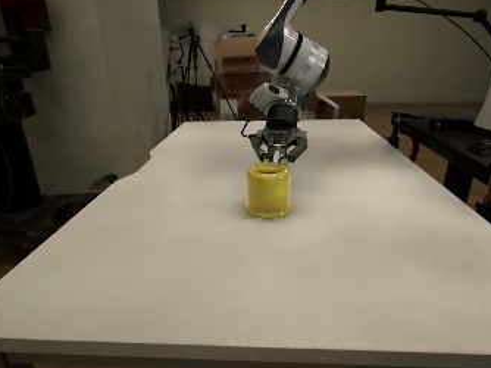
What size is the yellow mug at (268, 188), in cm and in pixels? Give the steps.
Real size ~ 11.3 cm
Endpoints: (268, 162), (268, 217)
Size in the image = 217 - 162 = 55 px
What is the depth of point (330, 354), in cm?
35.1
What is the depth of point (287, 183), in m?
0.611
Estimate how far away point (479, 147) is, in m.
0.716
